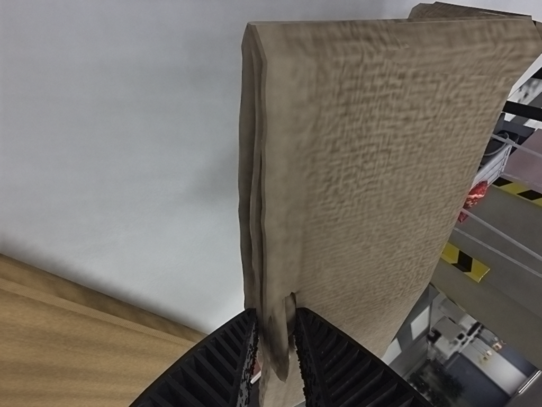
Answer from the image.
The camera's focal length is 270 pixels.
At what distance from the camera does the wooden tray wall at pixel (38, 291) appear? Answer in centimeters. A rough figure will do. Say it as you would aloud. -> twenty-one centimetres
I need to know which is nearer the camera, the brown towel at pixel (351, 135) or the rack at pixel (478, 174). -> the brown towel
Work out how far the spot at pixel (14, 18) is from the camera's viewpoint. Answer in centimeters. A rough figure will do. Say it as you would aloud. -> fifteen centimetres
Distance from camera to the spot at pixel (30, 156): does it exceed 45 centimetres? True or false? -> false
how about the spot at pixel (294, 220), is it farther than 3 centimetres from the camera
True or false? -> true
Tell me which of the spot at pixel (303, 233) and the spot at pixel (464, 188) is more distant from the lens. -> the spot at pixel (464, 188)
